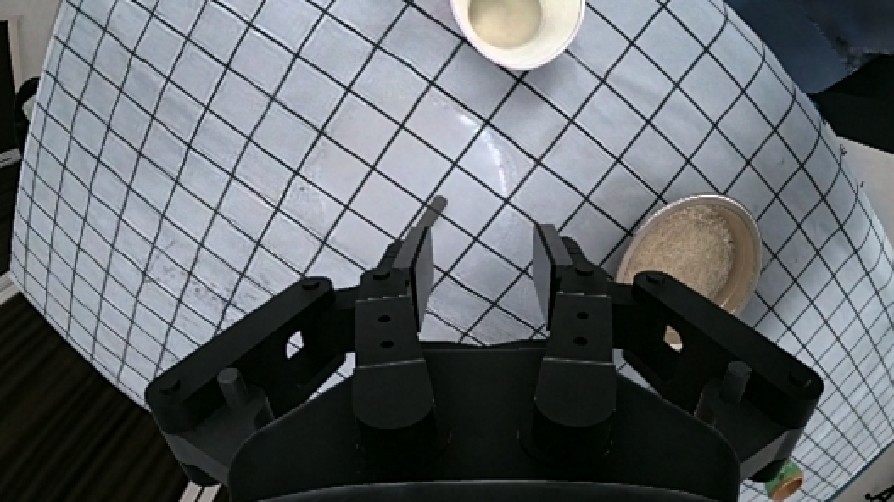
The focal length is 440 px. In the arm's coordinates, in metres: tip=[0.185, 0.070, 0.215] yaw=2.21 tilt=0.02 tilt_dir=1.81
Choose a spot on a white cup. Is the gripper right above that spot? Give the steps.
White cup: pixel (519, 14)
Spot straight below the gripper: (476, 155)
Offset right in the image: about 0.033 m
Offset up in the image: about 0.101 m
Image right, in the arm's axes = (cos(yaw), sin(yaw)) = (cos(2.21), sin(2.21)) = (-0.597, 0.803)
Image up, in the arm's axes = (-sin(yaw), cos(yaw)) = (-0.803, -0.597)
Move = offset right * image right + offset up * image up = 0.033 * (-0.597, 0.803) + 0.101 * (-0.803, -0.597) = (-0.101, -0.034) m
Goal = tip + move = (0.185, 0.070) + (-0.101, -0.034) = (0.084, 0.036) m
Length of the move = sqrt((-0.101)^2 + (-0.034)^2) = 0.107 m
Lined up (within 0.02 m)? 0.107 >= 0.02, so no
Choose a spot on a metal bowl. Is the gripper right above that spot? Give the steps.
Metal bowl: pixel (731, 294)
Spot straight below the gripper: (476, 155)
Offset right in the image: about 0.214 m
Offset up in the image: about -0.109 m
Image right, in the arm's axes = (cos(yaw), sin(yaw)) = (cos(2.21), sin(2.21)) = (-0.597, 0.803)
Image up, in the arm's axes = (-sin(yaw), cos(yaw)) = (-0.803, -0.597)
Move = offset right * image right + offset up * image up = 0.214 * (-0.597, 0.803) + (-0.109) * (-0.803, -0.597) = (-0.040, 0.237) m
Goal = tip + move = (0.185, 0.070) + (-0.040, 0.237) = (0.145, 0.307) m
Length of the move = sqrt((-0.040)^2 + 0.237^2) = 0.240 m
Lined up (within 0.02 m)? 0.240 >= 0.02, so no
